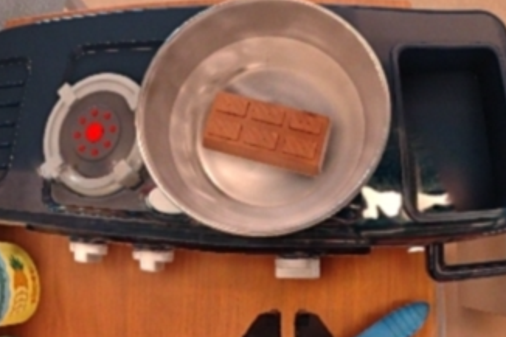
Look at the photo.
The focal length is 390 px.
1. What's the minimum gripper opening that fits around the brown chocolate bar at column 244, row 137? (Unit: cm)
About 3.2 centimeters across.
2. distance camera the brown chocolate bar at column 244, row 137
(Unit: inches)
The camera is 8.0 inches from the brown chocolate bar at column 244, row 137.
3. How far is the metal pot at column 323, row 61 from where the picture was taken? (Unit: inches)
Close to 8.6 inches.
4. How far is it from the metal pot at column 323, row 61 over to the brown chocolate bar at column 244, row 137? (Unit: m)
They're about 0.062 meters apart.
